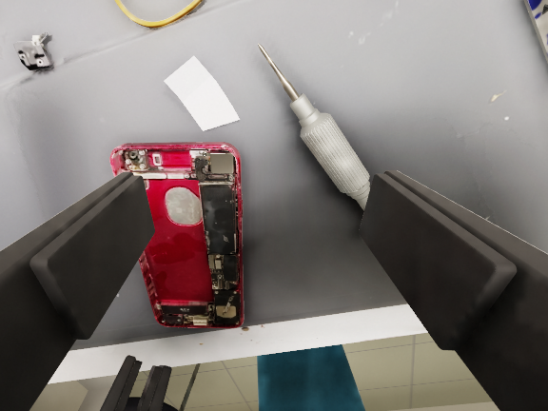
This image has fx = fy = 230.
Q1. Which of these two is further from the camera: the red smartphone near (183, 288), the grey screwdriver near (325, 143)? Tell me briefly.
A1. The red smartphone is deeper.

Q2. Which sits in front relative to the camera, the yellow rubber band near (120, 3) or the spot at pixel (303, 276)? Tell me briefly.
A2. The nearer one is the yellow rubber band near (120, 3).

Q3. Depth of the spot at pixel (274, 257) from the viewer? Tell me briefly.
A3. I'd say 153 mm.

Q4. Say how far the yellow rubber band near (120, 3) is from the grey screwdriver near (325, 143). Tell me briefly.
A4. ~100 mm

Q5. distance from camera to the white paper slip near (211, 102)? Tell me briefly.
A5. Looks like 103 mm.

